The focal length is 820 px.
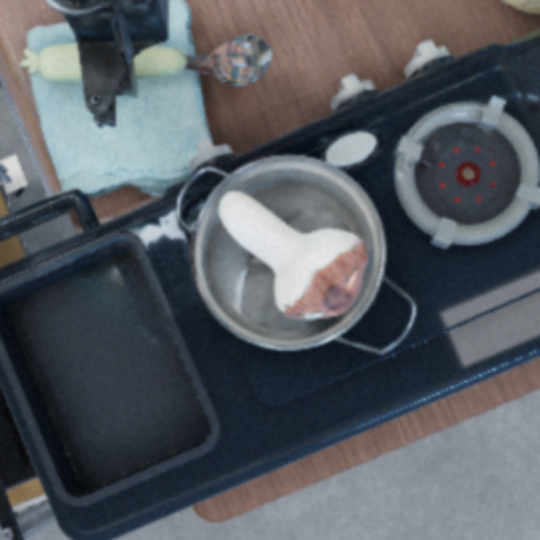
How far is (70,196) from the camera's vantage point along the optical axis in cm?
47.5

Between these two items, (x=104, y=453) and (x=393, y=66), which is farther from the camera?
(x=393, y=66)

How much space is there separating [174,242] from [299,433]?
129 mm

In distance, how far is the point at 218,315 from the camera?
1.370 ft

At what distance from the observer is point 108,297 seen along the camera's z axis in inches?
19.42

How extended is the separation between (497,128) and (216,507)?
273 mm

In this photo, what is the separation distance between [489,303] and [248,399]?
5.65 inches

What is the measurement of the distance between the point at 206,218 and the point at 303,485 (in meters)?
0.179

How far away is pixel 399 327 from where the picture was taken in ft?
1.510

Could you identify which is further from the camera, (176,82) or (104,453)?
(176,82)

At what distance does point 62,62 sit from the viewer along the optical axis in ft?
1.607

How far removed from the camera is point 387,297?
46.2cm

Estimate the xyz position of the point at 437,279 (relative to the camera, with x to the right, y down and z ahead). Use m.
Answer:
(0.093, 0.006, 0.464)

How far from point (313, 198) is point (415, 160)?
0.061 m

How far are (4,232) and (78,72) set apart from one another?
0.339 feet

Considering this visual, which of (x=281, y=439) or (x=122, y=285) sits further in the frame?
(x=122, y=285)

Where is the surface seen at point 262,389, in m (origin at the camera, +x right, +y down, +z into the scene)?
(-0.004, 0.067, 0.455)

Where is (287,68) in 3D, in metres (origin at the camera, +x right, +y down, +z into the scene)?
(0.011, -0.125, 0.530)

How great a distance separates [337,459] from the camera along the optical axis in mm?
496

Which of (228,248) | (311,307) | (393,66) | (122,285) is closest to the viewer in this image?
(311,307)

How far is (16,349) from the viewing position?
0.478 meters

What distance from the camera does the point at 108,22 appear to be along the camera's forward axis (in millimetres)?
409

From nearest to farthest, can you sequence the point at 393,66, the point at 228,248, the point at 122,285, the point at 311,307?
the point at 311,307 < the point at 228,248 < the point at 122,285 < the point at 393,66
